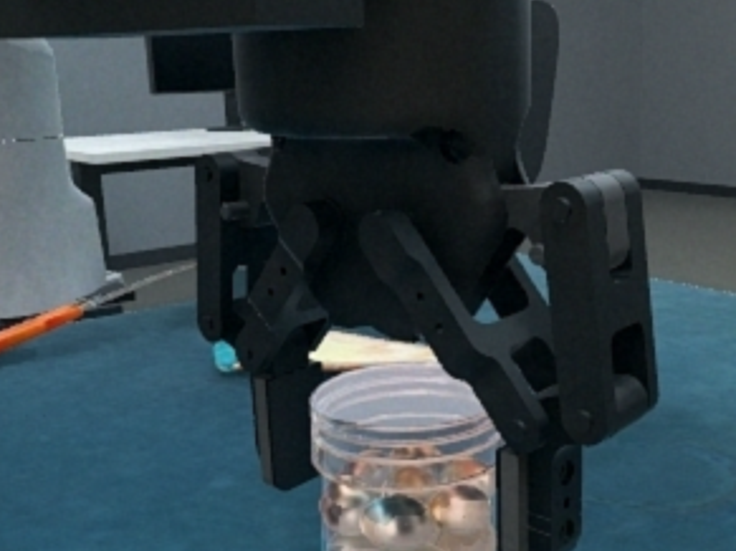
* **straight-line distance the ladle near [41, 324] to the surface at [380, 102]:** 21.3 inches
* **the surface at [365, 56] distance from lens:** 8.2 inches
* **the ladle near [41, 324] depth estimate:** 27.4 inches
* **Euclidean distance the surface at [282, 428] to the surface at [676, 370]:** 14.5 inches
